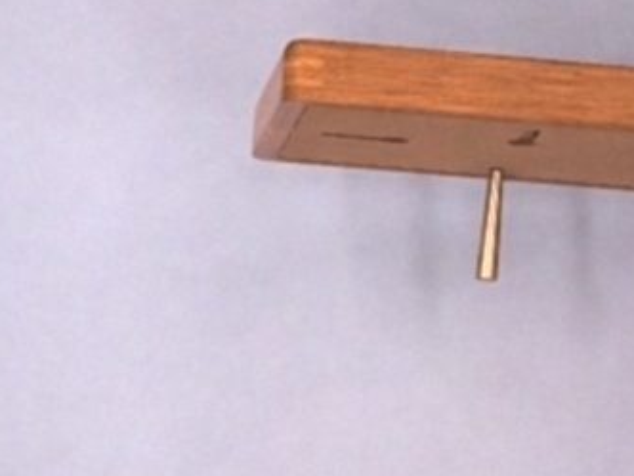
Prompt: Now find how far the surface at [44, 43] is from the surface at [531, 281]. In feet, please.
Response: 0.7 feet or so.

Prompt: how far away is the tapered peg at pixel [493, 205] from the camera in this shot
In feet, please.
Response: It's about 4.6 feet away.

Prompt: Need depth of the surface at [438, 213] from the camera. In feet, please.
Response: The camera is 4.8 feet from the surface at [438, 213].

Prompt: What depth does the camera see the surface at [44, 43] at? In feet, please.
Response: Close to 4.9 feet.

